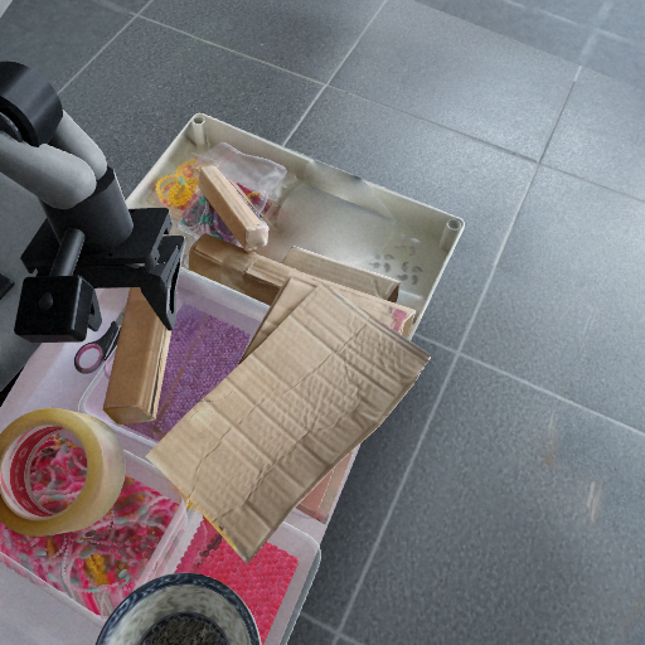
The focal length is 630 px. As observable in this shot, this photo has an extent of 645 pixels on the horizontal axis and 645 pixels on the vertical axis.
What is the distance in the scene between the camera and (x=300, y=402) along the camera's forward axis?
51.9 cm

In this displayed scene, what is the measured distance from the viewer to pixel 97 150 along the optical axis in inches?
17.95

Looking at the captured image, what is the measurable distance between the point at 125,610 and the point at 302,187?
497 mm

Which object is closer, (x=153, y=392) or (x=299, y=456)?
(x=299, y=456)

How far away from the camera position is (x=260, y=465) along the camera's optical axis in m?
0.491

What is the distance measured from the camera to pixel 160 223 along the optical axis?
49.1 cm

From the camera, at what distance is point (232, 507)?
474mm

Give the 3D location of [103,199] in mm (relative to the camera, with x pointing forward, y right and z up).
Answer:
(450, -156, 88)

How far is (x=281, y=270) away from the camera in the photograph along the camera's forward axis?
2.149 feet

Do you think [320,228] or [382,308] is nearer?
[382,308]

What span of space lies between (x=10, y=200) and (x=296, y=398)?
47.0cm

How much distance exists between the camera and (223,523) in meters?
0.468

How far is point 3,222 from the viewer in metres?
0.738

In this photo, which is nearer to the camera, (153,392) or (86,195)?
(86,195)

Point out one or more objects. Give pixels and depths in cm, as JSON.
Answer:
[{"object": "brown cardboard block", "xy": [247, 218], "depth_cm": 64.6}, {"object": "long brown block", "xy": [137, 401], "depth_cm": 54.8}]

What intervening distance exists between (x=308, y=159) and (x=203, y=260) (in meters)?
0.176

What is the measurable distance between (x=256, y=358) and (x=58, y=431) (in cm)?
19.6

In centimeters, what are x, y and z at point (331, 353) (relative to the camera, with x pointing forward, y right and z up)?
(54.1, 0.8, -2.7)
